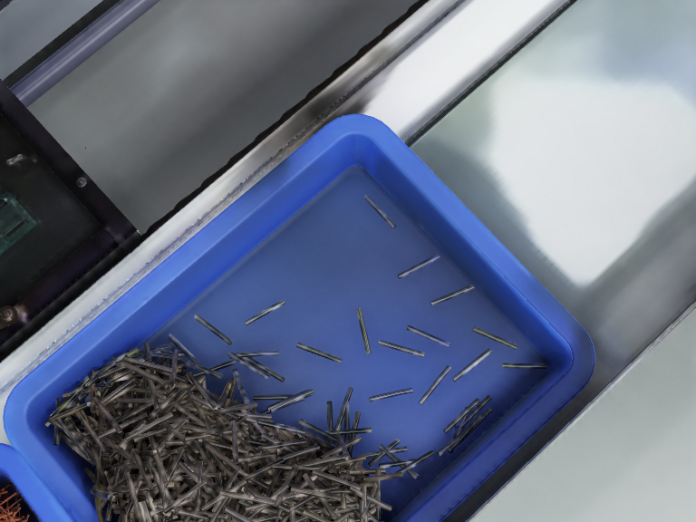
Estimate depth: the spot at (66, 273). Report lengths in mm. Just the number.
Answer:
582
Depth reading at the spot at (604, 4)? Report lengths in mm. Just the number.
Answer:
626
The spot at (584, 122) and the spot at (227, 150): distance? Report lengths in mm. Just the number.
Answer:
239
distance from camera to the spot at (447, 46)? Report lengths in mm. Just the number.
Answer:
621
